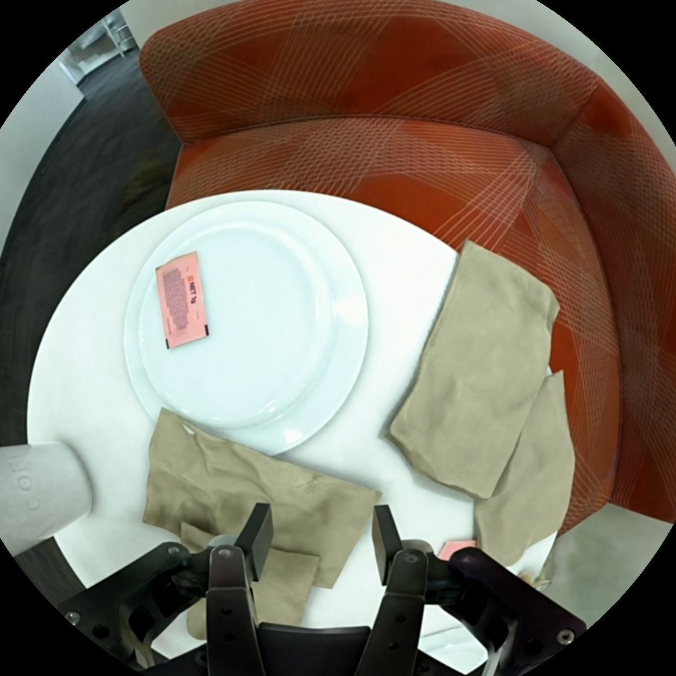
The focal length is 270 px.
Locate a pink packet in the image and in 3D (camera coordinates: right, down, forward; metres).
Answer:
[186, 285], at (-0.100, -0.035, 0.157)

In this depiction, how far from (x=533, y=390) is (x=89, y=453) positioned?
15.01 inches

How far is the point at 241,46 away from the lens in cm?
29.3

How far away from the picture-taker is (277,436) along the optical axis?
15.9 cm

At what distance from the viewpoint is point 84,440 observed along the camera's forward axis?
158 mm

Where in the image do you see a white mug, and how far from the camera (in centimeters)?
(63, 476), 12.1 centimeters

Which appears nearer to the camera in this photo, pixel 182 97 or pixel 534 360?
pixel 534 360

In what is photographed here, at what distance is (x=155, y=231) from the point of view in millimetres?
182

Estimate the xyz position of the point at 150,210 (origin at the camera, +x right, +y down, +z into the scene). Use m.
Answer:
(-0.937, -0.634, 1.009)

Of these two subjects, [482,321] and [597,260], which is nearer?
[482,321]

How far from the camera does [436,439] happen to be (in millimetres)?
155

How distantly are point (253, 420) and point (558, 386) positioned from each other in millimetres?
237

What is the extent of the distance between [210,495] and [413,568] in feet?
0.469

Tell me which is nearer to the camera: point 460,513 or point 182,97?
point 460,513

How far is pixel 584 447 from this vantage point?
1.353 ft

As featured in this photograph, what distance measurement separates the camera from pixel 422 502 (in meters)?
0.159

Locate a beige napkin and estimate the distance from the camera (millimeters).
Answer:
(501, 381), 162 millimeters

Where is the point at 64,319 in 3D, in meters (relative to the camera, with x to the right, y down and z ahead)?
(-0.278, -0.017, 0.171)

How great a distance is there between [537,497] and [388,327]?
0.194 m

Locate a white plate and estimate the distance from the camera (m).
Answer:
(300, 365), 0.155 m

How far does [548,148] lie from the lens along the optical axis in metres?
0.556
